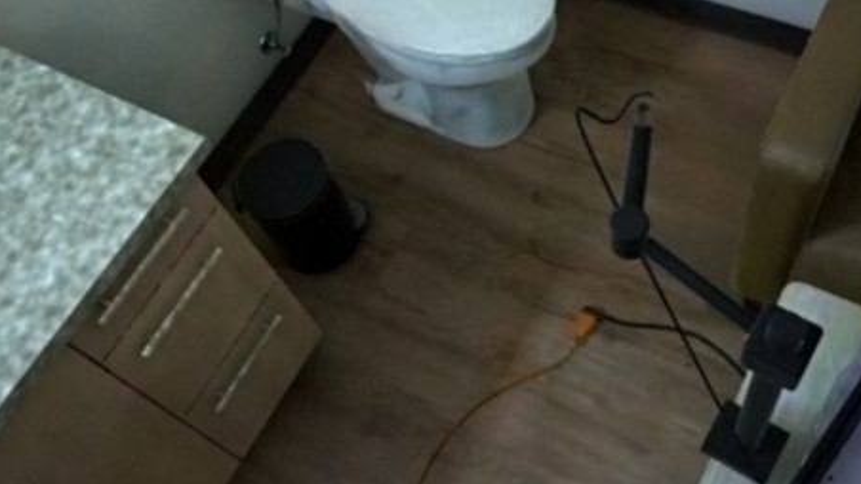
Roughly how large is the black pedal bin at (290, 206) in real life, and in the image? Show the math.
True size ≈ 35.0 cm
Edge pixels: (253, 153), (349, 257)
Size in pixels = √((349 − 253)² + (257 − 153)²) = 142 px
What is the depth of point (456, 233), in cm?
222.7
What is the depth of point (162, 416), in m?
1.60
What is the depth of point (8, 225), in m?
1.38
